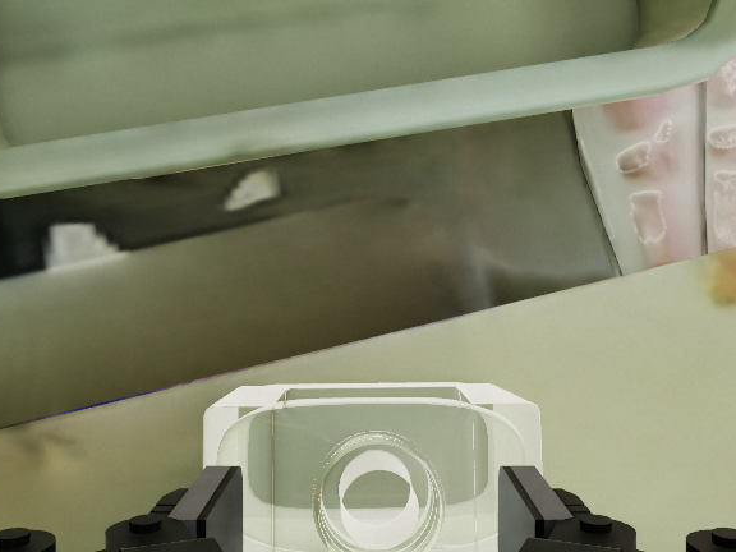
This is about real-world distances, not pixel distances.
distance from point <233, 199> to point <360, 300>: 0.095 m
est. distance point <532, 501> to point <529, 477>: 0.015 m
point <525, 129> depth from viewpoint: 0.510 m
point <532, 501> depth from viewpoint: 0.151 m
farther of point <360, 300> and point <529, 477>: Point <360, 300>
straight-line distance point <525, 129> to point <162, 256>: 0.224 m
